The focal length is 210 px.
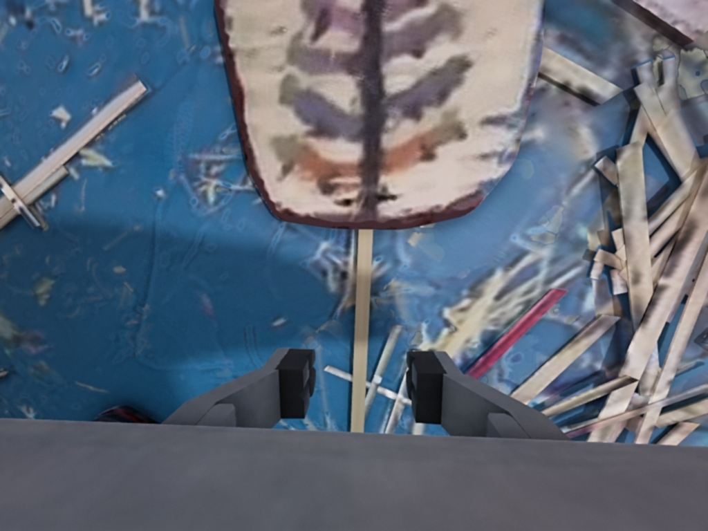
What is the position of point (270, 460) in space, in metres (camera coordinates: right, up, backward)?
(-0.012, -0.029, -0.032)

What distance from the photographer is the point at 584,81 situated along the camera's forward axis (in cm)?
11.7

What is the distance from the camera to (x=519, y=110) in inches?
4.55

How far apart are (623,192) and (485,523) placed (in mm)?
177

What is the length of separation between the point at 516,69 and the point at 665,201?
11.0cm

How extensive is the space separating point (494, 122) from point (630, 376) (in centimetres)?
16.9

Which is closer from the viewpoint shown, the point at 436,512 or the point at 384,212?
the point at 436,512

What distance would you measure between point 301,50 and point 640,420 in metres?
0.300

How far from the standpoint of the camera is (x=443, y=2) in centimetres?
11.2

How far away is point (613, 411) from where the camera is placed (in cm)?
13.0

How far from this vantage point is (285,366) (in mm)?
73

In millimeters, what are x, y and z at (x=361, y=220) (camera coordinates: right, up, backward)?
(5, 26, -124)

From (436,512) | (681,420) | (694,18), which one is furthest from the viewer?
(681,420)

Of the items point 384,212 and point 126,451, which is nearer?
point 126,451

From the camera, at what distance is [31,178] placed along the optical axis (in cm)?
13.4

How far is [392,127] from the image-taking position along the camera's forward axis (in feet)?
0.390

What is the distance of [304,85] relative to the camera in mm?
119
